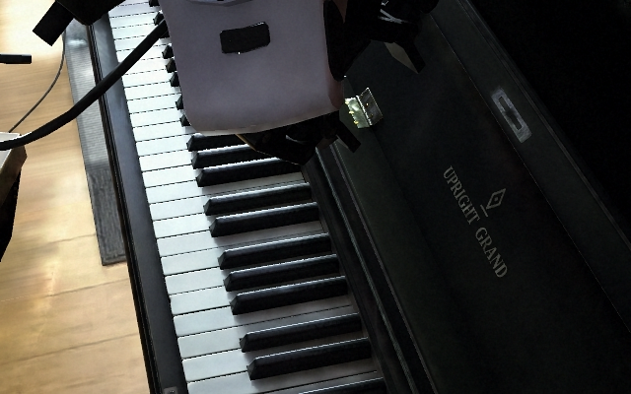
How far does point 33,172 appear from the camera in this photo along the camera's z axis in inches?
86.27

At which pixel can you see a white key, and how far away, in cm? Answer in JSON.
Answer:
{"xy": [181, 174], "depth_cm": 100.4}

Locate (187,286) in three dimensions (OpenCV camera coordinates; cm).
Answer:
(-10.7, 7.5, 89.5)

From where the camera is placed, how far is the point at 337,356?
2.722ft

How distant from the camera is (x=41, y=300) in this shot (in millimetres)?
1922

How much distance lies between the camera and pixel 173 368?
2.804 feet

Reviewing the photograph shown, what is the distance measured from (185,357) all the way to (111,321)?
1.076 m

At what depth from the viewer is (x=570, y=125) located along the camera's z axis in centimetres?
76.8

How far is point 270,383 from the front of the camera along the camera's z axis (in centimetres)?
81.7

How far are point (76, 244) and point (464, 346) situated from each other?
4.722ft

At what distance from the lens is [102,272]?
6.461ft

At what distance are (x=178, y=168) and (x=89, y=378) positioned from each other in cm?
87.8

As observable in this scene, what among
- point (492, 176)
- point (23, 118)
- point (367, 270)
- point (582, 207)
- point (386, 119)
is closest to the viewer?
point (582, 207)

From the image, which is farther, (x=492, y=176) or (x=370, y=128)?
(x=370, y=128)

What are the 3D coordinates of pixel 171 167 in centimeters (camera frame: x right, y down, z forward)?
(-13.7, -2.8, 101.4)

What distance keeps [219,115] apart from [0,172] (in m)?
0.658

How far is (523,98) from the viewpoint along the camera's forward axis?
2.283 feet

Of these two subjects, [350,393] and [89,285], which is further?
[89,285]
